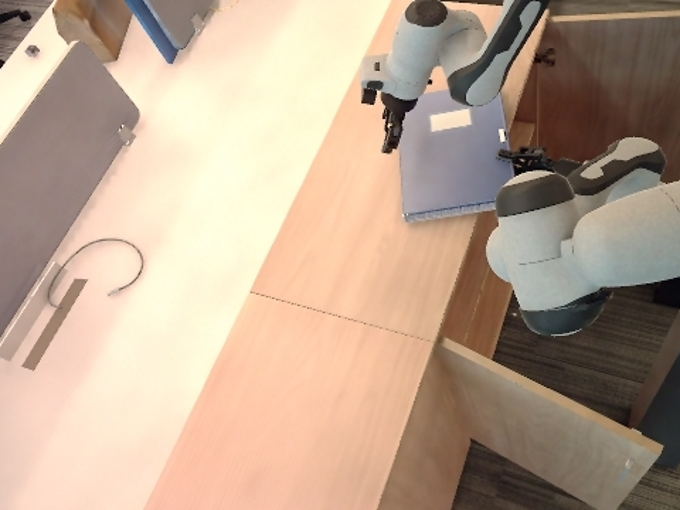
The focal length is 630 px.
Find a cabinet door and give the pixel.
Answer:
[585,449]

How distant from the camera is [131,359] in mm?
1529

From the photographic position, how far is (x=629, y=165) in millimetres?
1005

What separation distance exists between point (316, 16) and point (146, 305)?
1.019 metres

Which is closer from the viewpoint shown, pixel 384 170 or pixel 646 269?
pixel 646 269

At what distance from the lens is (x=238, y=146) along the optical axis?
69.78 inches

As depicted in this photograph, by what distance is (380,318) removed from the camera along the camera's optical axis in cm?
123.6

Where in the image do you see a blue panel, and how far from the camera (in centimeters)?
(139,13), 186.2 centimeters

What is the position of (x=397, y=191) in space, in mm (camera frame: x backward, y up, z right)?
(-1370, 138, 126)

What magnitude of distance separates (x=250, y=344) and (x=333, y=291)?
20.0 centimetres

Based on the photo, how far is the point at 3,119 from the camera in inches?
82.81

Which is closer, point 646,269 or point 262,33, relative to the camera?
point 646,269

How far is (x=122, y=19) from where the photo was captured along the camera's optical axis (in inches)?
84.81

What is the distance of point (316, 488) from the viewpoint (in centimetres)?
111.3

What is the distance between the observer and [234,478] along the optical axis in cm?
116.2

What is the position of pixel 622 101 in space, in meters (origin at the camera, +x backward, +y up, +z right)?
(-1.694, 0.424, 0.780)

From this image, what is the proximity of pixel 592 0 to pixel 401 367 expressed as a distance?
7.286 feet

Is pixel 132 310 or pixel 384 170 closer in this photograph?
pixel 384 170

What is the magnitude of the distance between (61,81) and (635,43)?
1443mm
